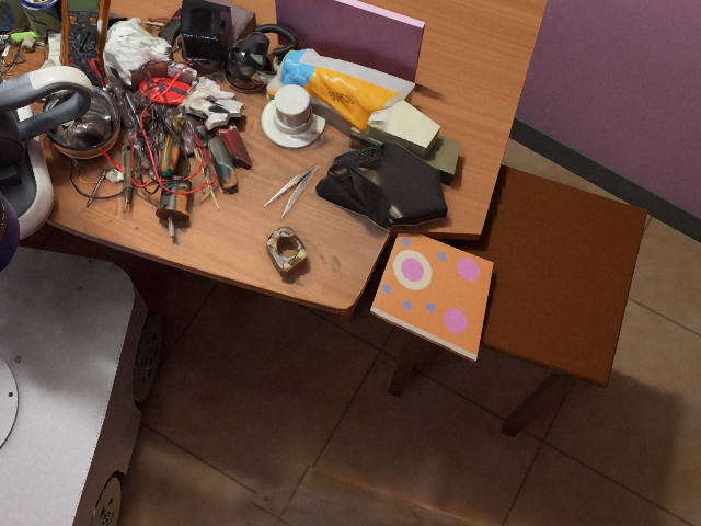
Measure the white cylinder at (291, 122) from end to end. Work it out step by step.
Physical size ≈ 9.4 cm
Endpoints: (274, 94), (306, 147)
Apparent size = √((306 - 274)² + (147 - 94)²) = 62 px
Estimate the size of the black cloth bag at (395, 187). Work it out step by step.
Physical size ≈ 19.2 cm
Endpoints: (334, 158), (446, 212)
Apparent size = √((446 - 334)² + (212 - 158)²) = 124 px
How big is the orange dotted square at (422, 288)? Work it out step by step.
Physical size ≈ 16.0 cm
Endpoints: (383, 273), (485, 313)
Apparent size = √((485 - 383)² + (313 - 273)²) = 110 px
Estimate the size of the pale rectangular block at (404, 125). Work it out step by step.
Physical size ≈ 10.6 cm
Endpoints: (371, 112), (437, 139)
Apparent size = √((437 - 371)² + (139 - 112)²) = 71 px
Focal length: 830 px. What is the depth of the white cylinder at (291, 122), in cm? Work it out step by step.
Distance from the camera = focal length · physical size / apparent size = 830 · 9.4 / 62 = 125.8 cm
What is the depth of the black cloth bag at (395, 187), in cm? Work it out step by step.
Distance from the camera = focal length · physical size / apparent size = 830 · 19.2 / 124 = 128.5 cm
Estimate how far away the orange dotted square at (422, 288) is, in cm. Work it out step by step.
Distance from the camera = focal length · physical size / apparent size = 830 · 16.0 / 110 = 120.7 cm
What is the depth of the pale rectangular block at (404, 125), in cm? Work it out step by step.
Distance from the camera = focal length · physical size / apparent size = 830 · 10.6 / 71 = 123.9 cm
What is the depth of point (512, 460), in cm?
178.6
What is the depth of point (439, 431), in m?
1.805
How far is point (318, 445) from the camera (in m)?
1.784
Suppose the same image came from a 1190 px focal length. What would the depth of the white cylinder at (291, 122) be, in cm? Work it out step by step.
Distance from the camera = focal length · physical size / apparent size = 1190 · 9.4 / 62 = 180.4 cm
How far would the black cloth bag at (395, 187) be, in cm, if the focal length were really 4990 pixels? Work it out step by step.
Distance from the camera = focal length · physical size / apparent size = 4990 · 19.2 / 124 = 772.6 cm
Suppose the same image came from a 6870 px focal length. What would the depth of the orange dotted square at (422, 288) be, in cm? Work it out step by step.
Distance from the camera = focal length · physical size / apparent size = 6870 · 16.0 / 110 = 999.3 cm
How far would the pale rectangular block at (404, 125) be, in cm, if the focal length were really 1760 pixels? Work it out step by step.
Distance from the camera = focal length · physical size / apparent size = 1760 · 10.6 / 71 = 262.8 cm
